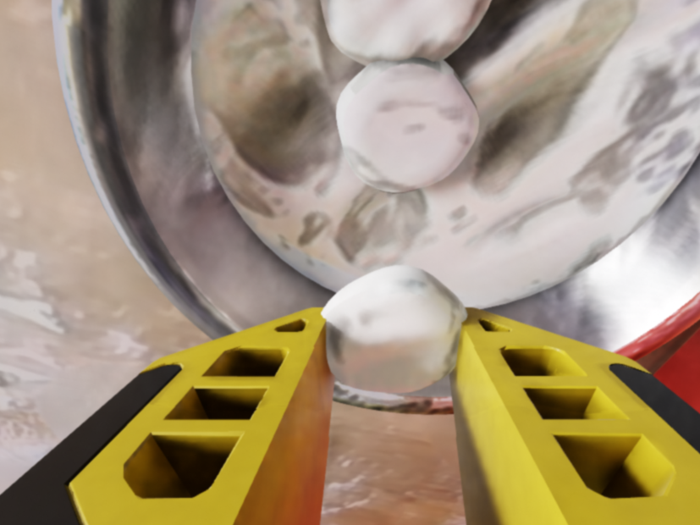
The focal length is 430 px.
Checking: how far is the white dough ball located at 419,107 from my camera right now? Roughly is fine.
=> Somewhere near 9 cm.
How wide do my fingers need to spread to hold the white dough ball located at 419,107? Roughly is fine.
=> 3 cm
